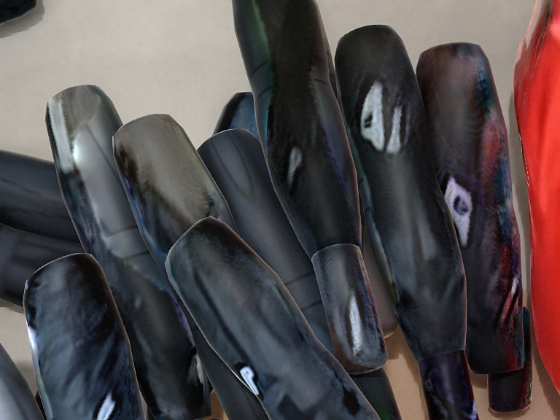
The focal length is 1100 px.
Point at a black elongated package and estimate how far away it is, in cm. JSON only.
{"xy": [68, 386], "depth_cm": 61.0}
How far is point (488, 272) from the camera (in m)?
0.71
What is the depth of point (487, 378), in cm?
75.5
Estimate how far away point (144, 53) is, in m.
0.83
